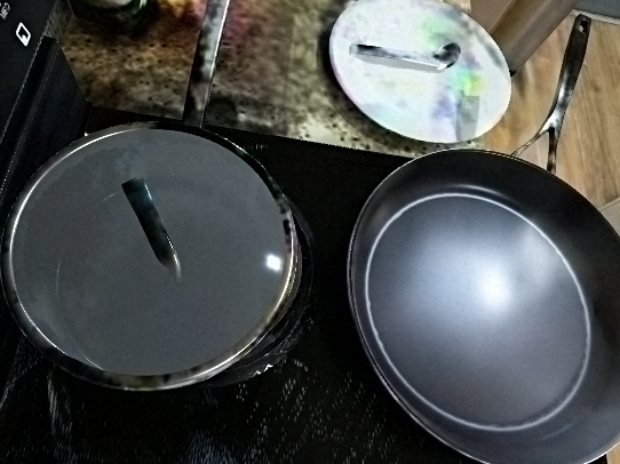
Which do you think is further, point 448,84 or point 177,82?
point 448,84

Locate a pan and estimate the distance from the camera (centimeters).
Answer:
(529, 324), 46.8 centimeters

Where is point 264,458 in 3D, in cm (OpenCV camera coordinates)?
(-4.2, 20.0, 37.4)

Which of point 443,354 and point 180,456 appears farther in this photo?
point 443,354

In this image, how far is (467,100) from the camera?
65.7 centimetres

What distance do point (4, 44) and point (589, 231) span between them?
0.565 m

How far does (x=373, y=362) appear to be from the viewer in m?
0.370

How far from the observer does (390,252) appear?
466 mm

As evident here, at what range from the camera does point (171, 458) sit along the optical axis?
0.357 meters

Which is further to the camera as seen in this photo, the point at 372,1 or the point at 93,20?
the point at 372,1

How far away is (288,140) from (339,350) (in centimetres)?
24.0

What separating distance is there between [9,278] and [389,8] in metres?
0.637

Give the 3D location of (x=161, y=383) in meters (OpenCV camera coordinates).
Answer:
(-0.101, 0.102, 0.283)

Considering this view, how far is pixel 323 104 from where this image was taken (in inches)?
23.88

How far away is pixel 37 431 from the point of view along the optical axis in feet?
1.123

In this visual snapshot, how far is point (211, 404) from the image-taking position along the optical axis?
1.249 feet

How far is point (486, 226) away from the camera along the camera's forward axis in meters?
0.505

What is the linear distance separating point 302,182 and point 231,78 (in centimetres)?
20.9
